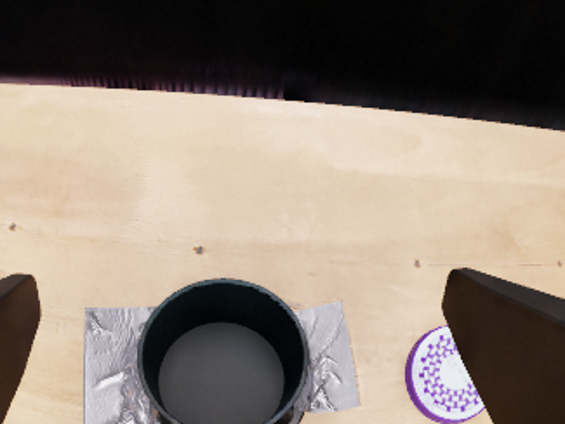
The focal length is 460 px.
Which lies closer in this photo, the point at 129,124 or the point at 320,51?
the point at 129,124

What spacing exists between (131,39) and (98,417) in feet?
1.765

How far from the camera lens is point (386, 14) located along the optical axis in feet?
1.984

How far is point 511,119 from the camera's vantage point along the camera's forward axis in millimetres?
753

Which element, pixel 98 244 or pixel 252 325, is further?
pixel 98 244

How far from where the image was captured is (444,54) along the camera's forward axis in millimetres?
645

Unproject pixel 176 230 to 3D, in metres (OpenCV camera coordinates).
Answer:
(-0.073, 0.013, 0.308)

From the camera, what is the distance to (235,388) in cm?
25.4

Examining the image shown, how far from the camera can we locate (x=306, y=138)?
36.6cm

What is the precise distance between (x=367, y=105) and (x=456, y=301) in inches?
27.93

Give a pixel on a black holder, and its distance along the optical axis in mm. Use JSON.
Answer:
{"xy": [204, 353], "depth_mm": 263}

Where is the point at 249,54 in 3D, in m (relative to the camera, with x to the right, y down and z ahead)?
(-0.043, -0.219, 0.609)

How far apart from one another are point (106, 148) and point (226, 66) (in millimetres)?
342

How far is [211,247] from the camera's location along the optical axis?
30.5 centimetres

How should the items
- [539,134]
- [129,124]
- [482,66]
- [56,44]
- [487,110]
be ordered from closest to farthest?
[129,124]
[539,134]
[56,44]
[482,66]
[487,110]

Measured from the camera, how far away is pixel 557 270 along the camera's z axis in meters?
0.328

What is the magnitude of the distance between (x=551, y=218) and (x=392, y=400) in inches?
8.53

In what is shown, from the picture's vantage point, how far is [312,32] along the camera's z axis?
0.656 meters
